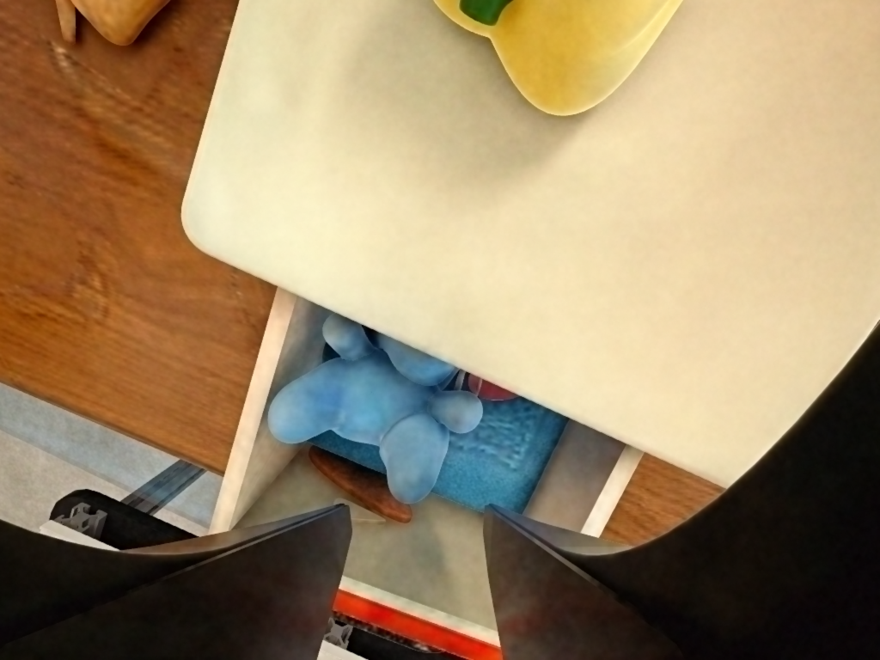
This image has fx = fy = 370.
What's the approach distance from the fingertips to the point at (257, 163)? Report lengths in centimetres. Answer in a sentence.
The point at (257, 163) is 0.7 cm ahead.
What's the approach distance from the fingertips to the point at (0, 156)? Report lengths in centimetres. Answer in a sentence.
The point at (0, 156) is 12.4 cm ahead.
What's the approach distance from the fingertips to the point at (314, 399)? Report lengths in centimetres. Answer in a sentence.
The point at (314, 399) is 0.9 cm ahead.
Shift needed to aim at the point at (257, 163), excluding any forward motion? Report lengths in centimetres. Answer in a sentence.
Shift 3.2 cm to the left and 9.5 cm up.
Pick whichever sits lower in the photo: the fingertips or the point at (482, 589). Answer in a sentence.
In the photo, the point at (482, 589) appears lower than the fingertips.
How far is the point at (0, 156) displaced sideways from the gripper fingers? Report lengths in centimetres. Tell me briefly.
Probably 21.2 cm to the left.
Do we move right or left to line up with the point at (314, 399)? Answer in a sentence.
The answer is left.
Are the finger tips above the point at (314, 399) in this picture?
No.
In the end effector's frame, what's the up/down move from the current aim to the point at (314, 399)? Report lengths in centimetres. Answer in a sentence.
Nudge it 3.5 cm up.
